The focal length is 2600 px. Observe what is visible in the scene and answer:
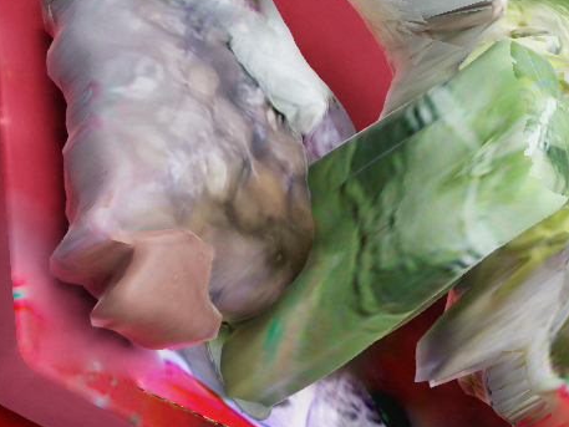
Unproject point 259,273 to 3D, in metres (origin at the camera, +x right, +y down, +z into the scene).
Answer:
(-0.018, 0.042, 1.839)

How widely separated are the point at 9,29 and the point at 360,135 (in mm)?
274

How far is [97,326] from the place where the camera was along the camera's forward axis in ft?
5.792

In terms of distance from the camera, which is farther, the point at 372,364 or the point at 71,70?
the point at 372,364

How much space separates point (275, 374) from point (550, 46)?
0.316m

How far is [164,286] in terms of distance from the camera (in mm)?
1745

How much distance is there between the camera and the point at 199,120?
181.0 cm

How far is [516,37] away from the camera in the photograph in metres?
1.929

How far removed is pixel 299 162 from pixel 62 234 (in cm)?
17.9

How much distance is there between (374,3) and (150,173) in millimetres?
240

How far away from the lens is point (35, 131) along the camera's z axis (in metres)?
1.880

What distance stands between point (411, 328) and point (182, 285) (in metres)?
0.372

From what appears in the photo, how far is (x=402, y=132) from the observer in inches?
72.14

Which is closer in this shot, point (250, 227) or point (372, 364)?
point (250, 227)

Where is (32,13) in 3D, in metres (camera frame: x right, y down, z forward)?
(-0.188, -0.150, 1.950)

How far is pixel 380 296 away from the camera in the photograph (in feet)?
5.856

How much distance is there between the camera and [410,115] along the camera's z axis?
1831 mm

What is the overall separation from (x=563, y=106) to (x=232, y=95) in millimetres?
244

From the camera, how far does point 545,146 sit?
1734mm

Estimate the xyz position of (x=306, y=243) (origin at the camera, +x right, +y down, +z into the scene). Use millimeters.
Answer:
(16, 21, 1867)
